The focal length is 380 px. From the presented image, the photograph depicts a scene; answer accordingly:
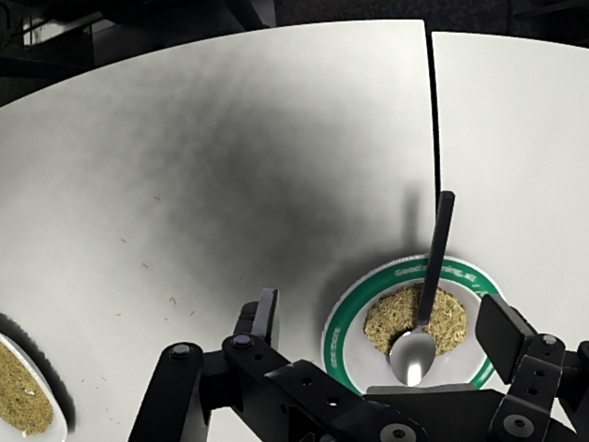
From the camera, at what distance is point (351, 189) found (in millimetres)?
311

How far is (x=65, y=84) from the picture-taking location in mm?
300

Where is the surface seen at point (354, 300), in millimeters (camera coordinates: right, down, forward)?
(45, 59, 282)

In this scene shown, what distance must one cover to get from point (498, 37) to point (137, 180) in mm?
332

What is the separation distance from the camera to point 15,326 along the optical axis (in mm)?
370

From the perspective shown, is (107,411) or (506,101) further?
(107,411)

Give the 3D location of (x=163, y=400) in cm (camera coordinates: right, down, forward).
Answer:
(-3.3, 4.2, 8.2)

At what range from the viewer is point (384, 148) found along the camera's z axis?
301 mm

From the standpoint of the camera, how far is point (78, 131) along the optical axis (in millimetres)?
310

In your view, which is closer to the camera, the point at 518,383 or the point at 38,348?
the point at 518,383

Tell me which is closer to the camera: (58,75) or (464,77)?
(464,77)

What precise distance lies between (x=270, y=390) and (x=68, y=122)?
0.331 metres

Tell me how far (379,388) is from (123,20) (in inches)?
43.38

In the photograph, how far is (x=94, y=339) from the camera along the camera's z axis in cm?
36.4

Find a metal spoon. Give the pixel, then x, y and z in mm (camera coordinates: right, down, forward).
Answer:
[418, 354], at (113, 121, 323)

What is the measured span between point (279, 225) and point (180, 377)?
0.768ft

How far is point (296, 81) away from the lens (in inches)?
11.50

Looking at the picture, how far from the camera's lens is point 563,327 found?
329mm
